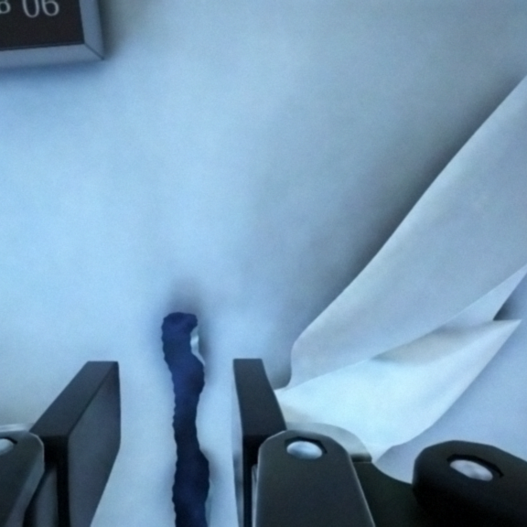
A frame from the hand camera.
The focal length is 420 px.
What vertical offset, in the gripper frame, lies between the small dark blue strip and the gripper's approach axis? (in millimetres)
Down 52 millimeters

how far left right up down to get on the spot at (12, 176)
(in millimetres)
Left 53 millimeters, then up 57 millimeters

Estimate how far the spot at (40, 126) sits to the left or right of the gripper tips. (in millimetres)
Left 42 millimeters

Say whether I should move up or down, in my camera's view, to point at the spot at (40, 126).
Up

